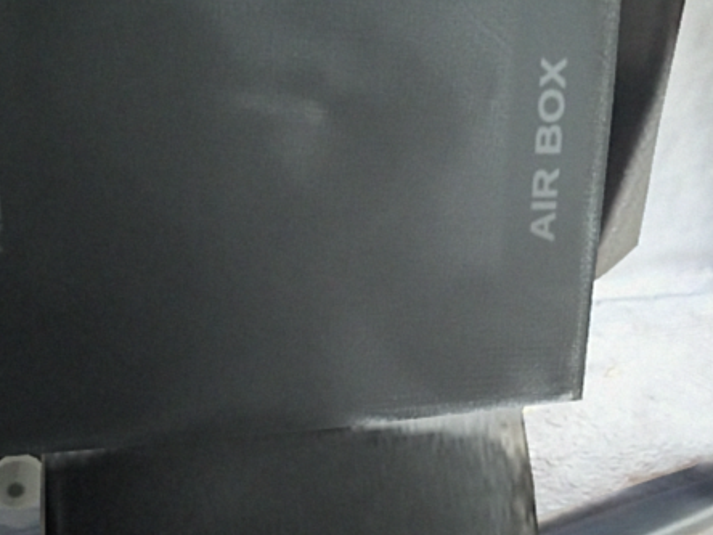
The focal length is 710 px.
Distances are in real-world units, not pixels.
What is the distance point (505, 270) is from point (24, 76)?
88 mm

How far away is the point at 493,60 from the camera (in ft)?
0.42

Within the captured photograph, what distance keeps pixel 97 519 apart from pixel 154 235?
0.05m

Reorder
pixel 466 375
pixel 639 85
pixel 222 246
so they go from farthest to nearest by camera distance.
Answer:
pixel 639 85, pixel 466 375, pixel 222 246

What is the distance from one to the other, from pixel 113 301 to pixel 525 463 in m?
0.08

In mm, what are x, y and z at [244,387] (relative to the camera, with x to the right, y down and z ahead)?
(-19, 21, 121)

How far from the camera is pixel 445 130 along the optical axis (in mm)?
126

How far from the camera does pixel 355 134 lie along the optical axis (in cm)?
12.0

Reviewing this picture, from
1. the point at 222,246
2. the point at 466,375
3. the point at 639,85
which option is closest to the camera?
the point at 222,246

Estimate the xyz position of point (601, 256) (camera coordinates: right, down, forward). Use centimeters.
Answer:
(6.3, -0.3, 19.0)

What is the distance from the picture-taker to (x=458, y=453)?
13.7cm

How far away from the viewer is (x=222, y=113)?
0.11 metres

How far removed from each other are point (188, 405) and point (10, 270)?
0.04 m

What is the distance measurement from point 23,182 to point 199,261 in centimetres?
2.9

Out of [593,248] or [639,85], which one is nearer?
[593,248]

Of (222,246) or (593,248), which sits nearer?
(222,246)

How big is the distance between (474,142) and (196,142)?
0.05 metres

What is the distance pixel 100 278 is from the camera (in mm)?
110

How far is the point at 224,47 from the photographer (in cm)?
11.0

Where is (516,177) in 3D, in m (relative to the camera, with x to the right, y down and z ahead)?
(0.029, -0.016, 0.132)

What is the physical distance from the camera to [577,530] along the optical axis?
0.16m

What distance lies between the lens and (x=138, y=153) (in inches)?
4.27
